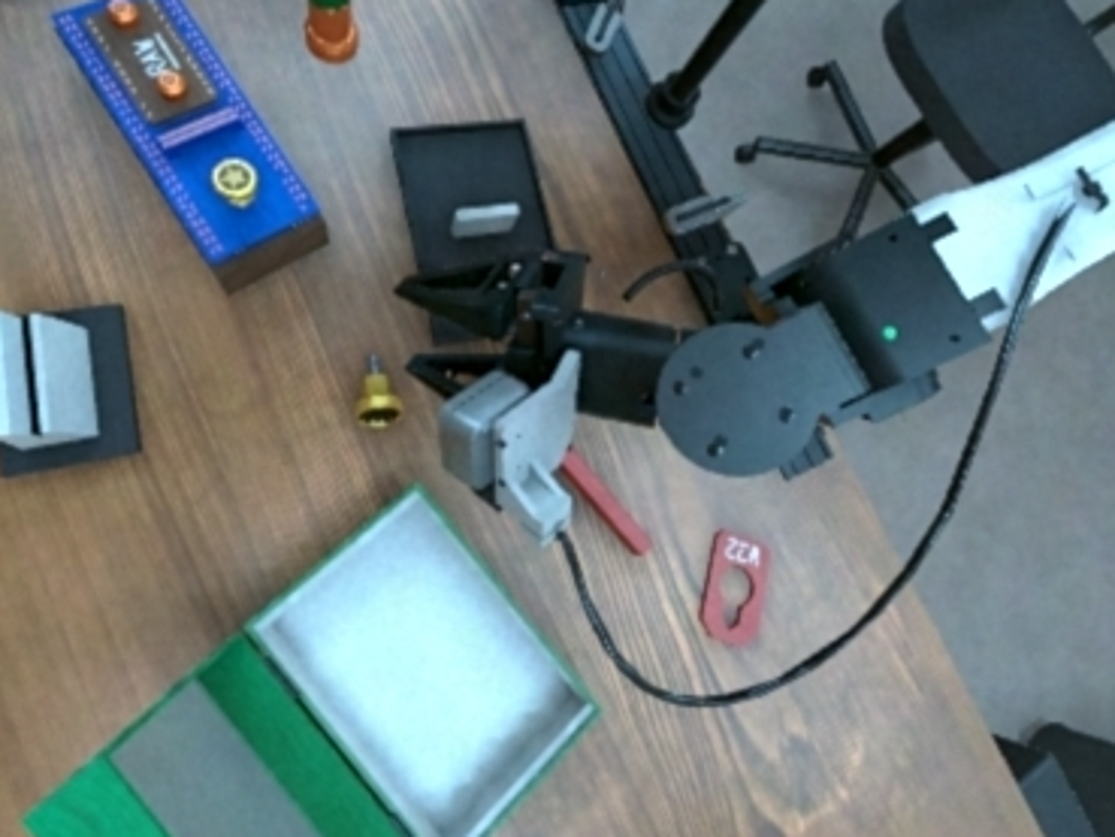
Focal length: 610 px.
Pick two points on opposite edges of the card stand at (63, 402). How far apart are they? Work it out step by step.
Actual size ≈ 11.9 cm
Edge pixels: (54, 311), (70, 464)
Apparent size = √((70 - 54)² + (464 - 311)²) = 154 px
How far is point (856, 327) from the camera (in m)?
0.28
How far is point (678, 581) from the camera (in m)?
0.55
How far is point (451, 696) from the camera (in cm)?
48.1
